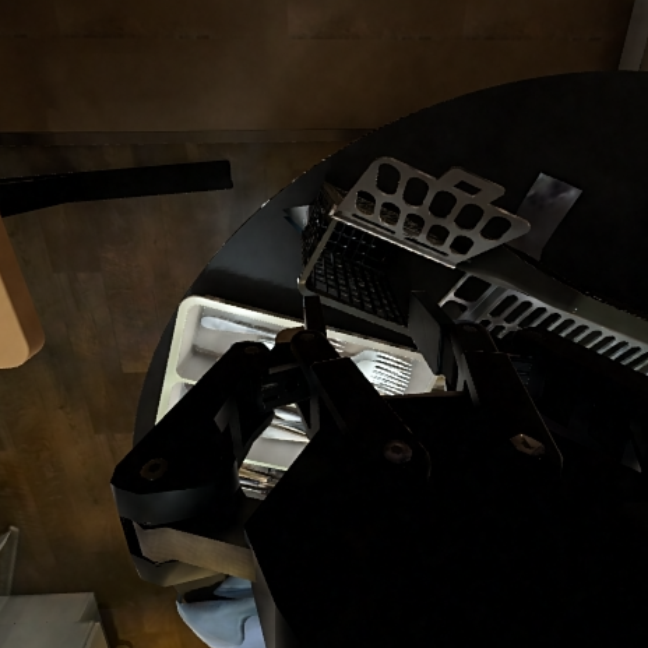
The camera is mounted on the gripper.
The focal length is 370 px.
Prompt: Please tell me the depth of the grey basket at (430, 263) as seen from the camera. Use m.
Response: About 0.298 metres.

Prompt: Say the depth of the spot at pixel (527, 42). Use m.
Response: About 0.903 metres.

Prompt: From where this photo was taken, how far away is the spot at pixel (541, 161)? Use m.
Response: About 0.358 metres.

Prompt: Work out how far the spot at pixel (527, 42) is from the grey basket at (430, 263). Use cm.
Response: About 102.5 centimetres.

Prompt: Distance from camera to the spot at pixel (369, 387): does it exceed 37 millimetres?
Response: Yes.

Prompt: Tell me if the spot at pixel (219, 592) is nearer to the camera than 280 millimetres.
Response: No.

